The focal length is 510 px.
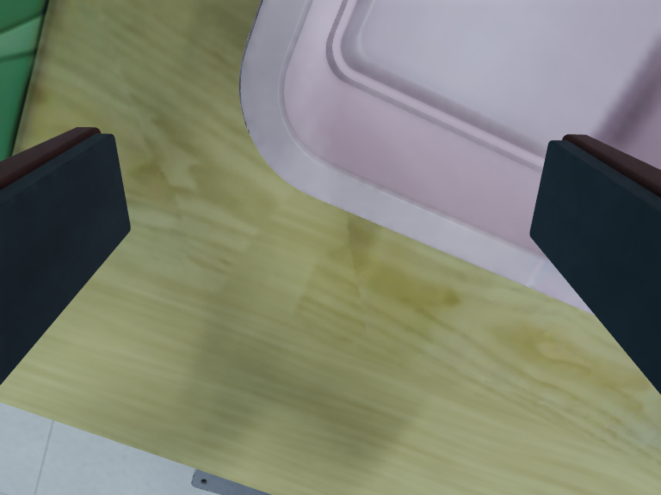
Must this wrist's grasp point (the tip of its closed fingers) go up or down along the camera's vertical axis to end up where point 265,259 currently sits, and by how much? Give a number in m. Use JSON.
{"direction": "down", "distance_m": 0.025}

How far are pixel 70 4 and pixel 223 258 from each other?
153 millimetres

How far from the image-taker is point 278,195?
29.3 centimetres

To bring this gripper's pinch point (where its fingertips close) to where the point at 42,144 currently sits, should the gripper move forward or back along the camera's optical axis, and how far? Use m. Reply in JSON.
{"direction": "back", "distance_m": 0.028}

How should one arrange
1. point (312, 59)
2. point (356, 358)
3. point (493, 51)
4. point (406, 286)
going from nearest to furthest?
point (312, 59)
point (493, 51)
point (406, 286)
point (356, 358)

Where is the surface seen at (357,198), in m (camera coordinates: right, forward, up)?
(0.008, 0.143, 0.014)

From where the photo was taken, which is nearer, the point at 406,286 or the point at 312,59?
the point at 312,59

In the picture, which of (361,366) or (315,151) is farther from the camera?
(361,366)

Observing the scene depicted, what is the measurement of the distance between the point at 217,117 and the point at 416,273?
0.490ft

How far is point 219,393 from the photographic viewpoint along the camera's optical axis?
1.168 feet

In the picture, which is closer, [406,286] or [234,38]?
[234,38]

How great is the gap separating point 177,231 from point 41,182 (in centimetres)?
24.0

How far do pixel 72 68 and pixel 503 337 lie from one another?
0.982 feet

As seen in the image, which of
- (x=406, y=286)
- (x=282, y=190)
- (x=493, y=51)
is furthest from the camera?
(x=406, y=286)

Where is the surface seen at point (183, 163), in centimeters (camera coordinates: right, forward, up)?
(-8.2, 28.5, 4.7)

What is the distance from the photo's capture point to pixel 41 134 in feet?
0.91

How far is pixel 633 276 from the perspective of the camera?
0.07 meters

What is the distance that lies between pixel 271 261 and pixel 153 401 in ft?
0.47

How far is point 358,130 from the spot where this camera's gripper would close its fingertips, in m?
0.07

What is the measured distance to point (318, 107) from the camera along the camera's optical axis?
16.8cm

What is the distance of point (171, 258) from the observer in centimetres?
31.0

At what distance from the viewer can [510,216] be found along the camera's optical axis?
16.8 centimetres

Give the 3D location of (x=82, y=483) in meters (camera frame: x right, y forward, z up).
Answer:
(-0.716, 1.464, -0.682)

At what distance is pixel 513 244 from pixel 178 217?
0.681 feet

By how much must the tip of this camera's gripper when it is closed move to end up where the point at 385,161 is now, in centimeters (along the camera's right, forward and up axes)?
(1.7, 5.1, 0.9)

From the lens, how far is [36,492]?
4.860 ft

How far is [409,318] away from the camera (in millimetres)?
329
